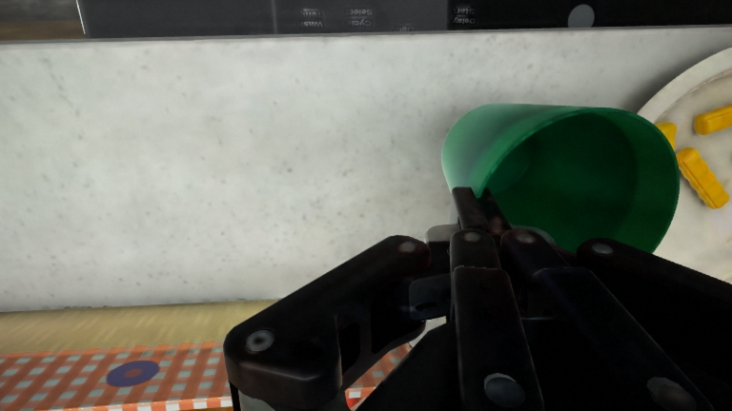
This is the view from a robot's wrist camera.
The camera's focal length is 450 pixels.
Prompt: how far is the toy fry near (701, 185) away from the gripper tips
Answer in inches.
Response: 8.2 inches.

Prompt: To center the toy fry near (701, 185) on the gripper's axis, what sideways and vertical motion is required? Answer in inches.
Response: 6.7 inches right / 1.4 inches down.

